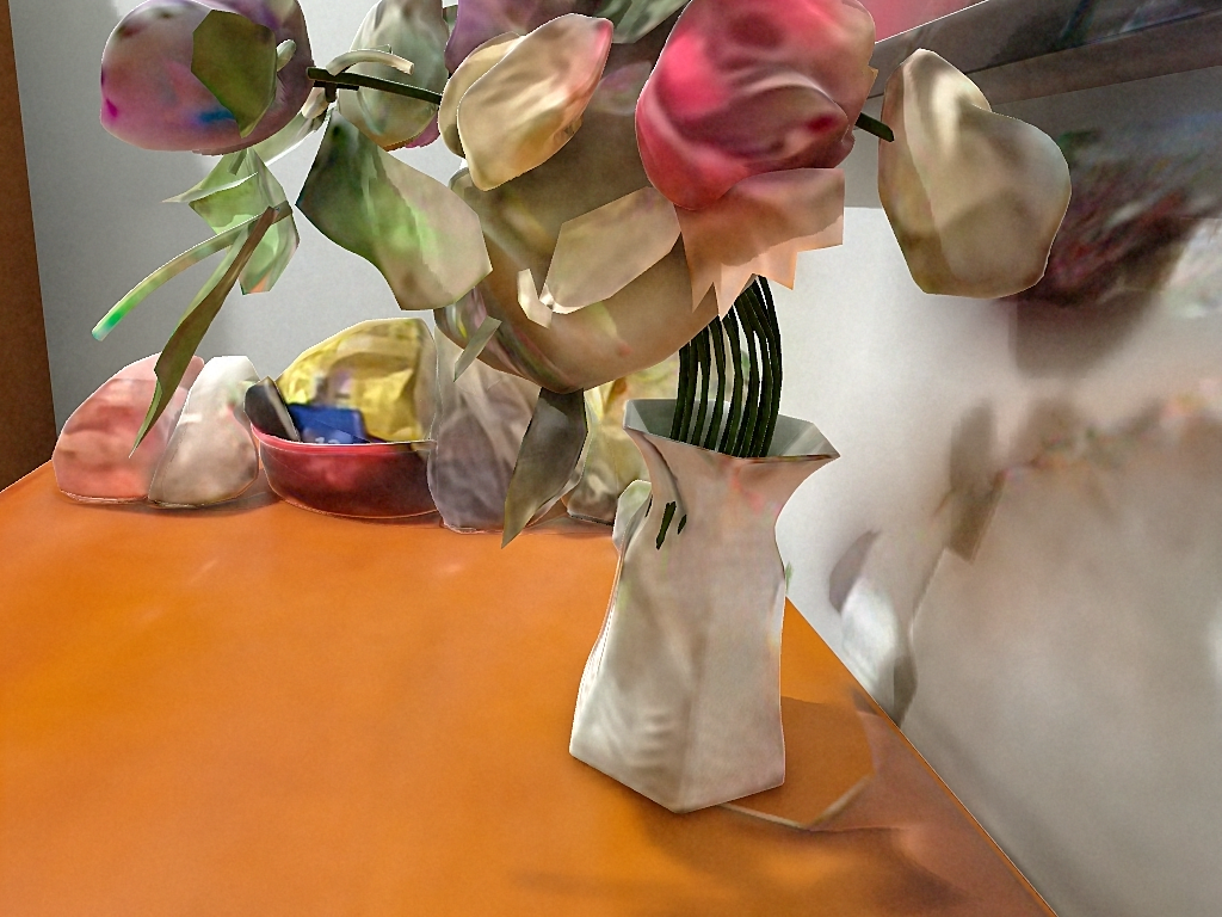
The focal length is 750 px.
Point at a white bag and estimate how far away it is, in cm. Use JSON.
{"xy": [192, 461], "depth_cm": 57.0}
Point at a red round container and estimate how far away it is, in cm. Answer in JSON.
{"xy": [374, 484], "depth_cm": 58.0}
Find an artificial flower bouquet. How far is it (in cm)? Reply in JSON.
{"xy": [679, 167], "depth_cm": 17.6}
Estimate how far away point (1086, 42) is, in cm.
25.8
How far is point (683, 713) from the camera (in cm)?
32.8
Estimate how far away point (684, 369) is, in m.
0.32
